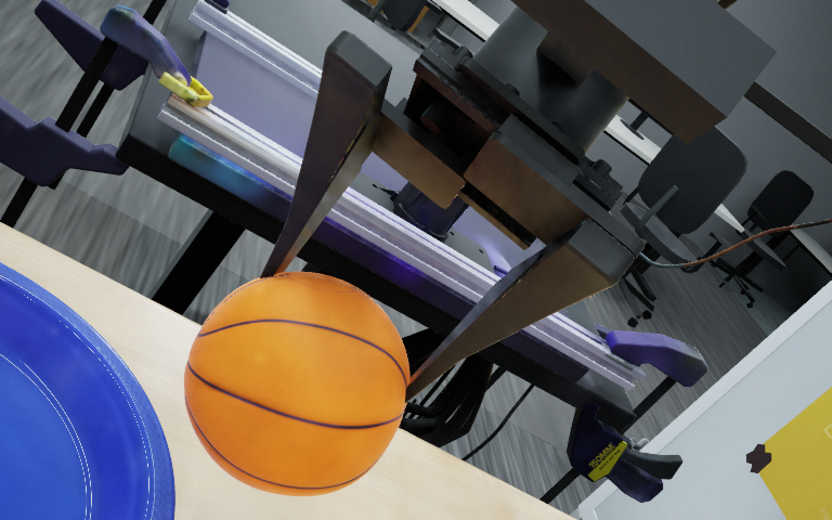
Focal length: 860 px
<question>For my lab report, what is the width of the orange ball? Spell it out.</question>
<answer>eighty-four millimetres</answer>
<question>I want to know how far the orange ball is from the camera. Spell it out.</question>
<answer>three hundred three millimetres</answer>
